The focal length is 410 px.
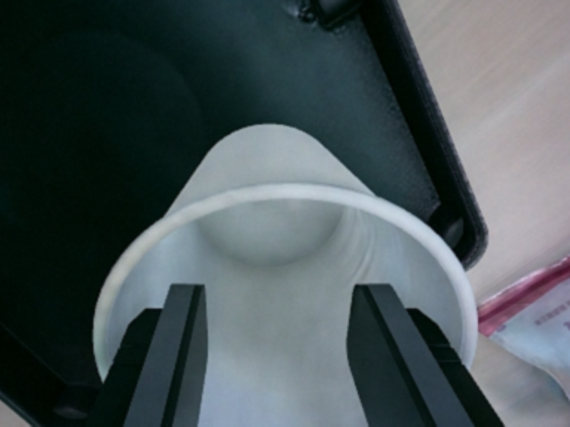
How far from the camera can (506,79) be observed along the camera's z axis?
0.208 m

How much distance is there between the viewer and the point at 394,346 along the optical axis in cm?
7.0

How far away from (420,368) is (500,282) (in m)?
0.224

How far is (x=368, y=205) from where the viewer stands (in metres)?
0.066

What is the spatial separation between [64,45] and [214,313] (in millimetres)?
143

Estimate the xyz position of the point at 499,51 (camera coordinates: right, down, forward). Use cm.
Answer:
(10.0, -7.6, 20.2)

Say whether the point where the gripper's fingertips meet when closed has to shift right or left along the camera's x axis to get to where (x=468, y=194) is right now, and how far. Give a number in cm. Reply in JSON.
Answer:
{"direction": "right", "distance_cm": 8.2}

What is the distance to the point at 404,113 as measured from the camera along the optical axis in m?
0.203

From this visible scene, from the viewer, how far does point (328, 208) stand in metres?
0.151

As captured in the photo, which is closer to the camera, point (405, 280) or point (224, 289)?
point (405, 280)

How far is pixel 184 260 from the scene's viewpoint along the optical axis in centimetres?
13.0

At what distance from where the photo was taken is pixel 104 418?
5.8cm

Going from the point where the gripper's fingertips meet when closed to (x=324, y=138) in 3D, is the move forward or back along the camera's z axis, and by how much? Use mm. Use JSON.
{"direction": "forward", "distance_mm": 120}

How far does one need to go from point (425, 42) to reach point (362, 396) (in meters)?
0.170

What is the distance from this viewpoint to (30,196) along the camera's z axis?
0.679ft

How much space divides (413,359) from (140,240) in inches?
1.91

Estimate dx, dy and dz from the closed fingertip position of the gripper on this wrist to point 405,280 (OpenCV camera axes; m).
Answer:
(0.031, -0.009, 0.018)

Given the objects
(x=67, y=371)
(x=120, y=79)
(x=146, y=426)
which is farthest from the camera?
(x=67, y=371)

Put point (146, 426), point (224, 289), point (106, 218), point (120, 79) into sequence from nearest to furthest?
point (146, 426) < point (224, 289) < point (120, 79) < point (106, 218)

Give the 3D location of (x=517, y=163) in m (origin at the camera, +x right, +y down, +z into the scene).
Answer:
(0.122, -0.026, 0.228)

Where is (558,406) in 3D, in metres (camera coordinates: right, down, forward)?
(0.195, 0.139, 0.313)

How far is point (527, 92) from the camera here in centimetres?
21.2

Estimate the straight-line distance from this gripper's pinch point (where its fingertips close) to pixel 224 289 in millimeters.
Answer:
57

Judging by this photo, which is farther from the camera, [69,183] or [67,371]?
[67,371]

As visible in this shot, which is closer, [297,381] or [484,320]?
[297,381]

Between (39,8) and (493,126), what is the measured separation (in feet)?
0.733

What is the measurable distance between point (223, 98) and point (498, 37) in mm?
131
